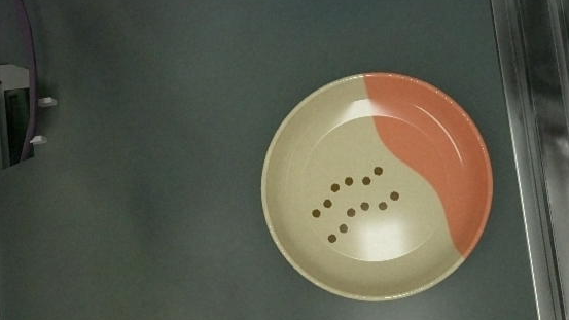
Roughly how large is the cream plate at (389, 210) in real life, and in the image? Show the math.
Actual size ≈ 16.0 cm
Edges: (261, 186), (492, 186)
Apparent size = 492 - 261 = 231 px
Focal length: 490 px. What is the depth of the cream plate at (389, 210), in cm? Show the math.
Depth = focal length · actual size / apparent size = 490 · 16.0 / 231 = 33.9 cm
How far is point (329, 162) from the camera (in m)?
0.361
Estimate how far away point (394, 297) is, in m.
0.331
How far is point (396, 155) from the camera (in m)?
0.354
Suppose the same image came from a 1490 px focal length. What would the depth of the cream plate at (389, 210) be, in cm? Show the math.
Depth = focal length · actual size / apparent size = 1490 · 16.0 / 231 = 103.2 cm
